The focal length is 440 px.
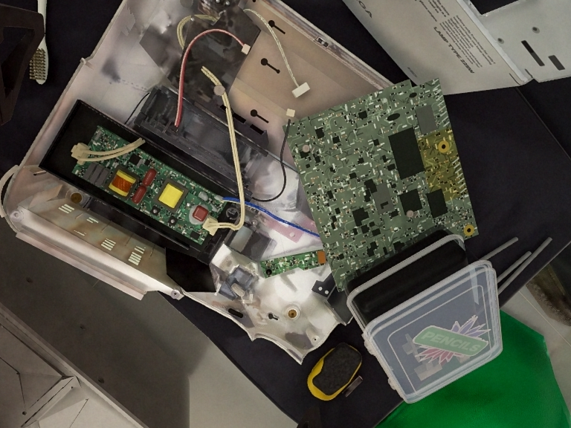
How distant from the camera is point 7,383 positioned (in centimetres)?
42.3

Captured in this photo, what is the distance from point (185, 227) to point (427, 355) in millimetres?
233

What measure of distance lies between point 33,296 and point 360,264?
0.353 meters

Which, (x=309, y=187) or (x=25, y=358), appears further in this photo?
(x=25, y=358)

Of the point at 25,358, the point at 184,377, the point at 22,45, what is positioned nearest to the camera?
the point at 22,45

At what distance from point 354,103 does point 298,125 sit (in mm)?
49

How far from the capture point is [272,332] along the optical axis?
0.429 meters

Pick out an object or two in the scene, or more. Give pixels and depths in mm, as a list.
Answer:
- clear plastic box (416, 283): 335 mm

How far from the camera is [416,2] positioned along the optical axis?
31.6 cm

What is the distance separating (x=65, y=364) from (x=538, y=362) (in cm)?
78.4

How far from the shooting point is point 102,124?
1.171ft

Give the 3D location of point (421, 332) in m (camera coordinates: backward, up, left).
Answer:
(-0.345, -0.091, -0.104)

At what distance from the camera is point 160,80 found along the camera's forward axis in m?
0.384

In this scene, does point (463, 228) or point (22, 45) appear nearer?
point (22, 45)

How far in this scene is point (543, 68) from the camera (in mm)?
282

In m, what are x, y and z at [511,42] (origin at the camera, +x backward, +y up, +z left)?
(-0.284, 0.108, -0.142)

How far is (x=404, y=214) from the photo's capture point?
37.7 cm

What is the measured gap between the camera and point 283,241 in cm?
43.2
